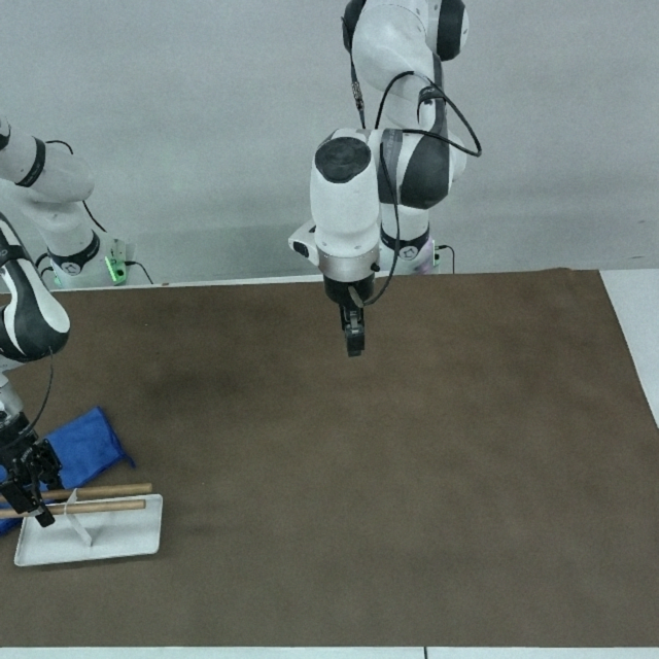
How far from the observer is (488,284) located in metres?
1.483

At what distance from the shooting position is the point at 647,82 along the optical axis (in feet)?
5.853

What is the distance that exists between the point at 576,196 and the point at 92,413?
159.4cm

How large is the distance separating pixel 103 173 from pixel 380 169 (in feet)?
4.631

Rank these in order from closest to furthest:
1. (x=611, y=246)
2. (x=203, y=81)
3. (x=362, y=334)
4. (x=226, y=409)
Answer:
(x=362, y=334), (x=226, y=409), (x=203, y=81), (x=611, y=246)

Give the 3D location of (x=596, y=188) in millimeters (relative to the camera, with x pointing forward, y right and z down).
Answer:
(2058, 845, -444)

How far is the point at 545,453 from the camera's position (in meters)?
1.207

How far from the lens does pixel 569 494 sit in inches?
45.39

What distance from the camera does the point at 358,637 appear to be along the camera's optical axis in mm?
1020

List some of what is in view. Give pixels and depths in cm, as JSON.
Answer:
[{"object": "white stand", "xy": [114, 534], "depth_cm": 112.3}]

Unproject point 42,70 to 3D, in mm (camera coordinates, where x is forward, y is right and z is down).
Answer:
(1744, -769, -694)

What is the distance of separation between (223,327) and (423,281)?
46.8 centimetres

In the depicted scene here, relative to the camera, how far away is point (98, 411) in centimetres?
132.1

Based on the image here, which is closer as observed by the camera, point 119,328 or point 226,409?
point 226,409

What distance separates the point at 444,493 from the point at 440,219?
1192 mm

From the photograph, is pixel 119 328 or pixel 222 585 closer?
pixel 222 585

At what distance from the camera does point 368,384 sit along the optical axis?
133.1 cm

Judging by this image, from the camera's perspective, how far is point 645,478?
3.821 ft
